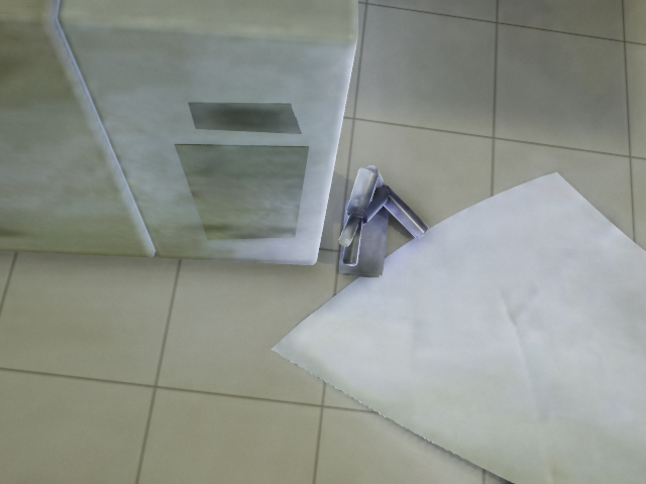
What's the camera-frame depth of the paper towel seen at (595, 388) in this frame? 46.9 centimeters.
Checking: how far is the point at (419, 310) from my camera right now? 49.4 centimeters.
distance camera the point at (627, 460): 45.0 centimeters.
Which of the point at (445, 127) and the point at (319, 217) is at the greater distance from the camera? The point at (445, 127).
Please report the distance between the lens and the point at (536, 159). 55.2 centimeters.
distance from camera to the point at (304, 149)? 33.3 centimeters.
